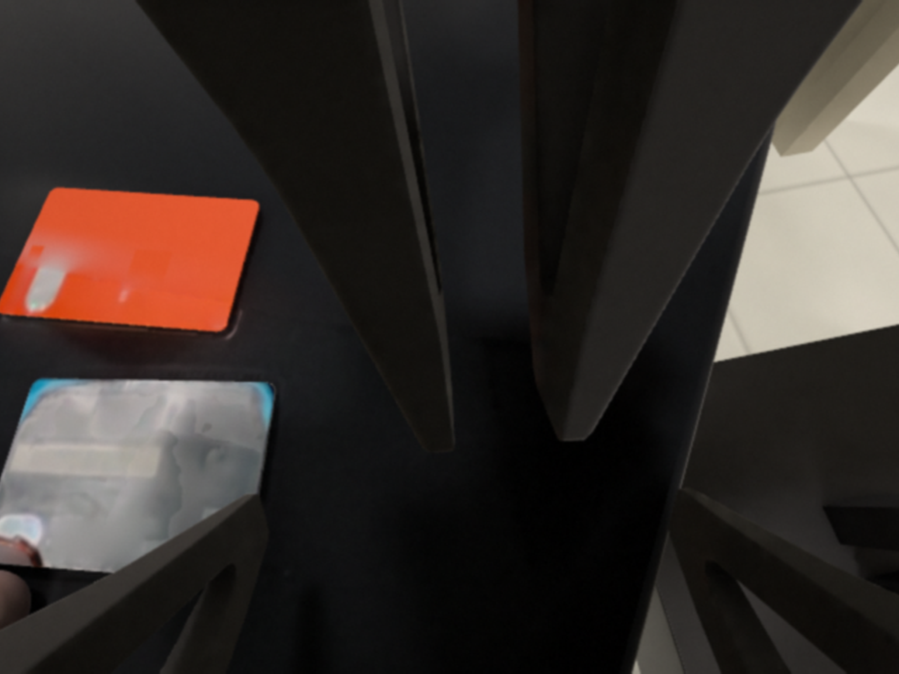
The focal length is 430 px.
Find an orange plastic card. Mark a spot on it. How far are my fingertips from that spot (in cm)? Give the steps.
Where the fingertips would meet: pixel (466, 511), depth ≈ 10.3 cm
Orange plastic card: pixel (204, 259), depth ≈ 15.7 cm
Ahead = object depth - fingertip depth = 15.7 - 10.3 = 5.4 cm
Right of the fingertips ≈ -9.5 cm
Down from the fingertips ≈ -7.1 cm
Total distance = √(ahead² + right² + down²) = √(5.4² + (-9.5)² + (-7.1)²) = 13.0 cm
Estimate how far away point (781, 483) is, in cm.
61.4
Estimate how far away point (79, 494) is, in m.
0.130
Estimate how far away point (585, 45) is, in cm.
4.7
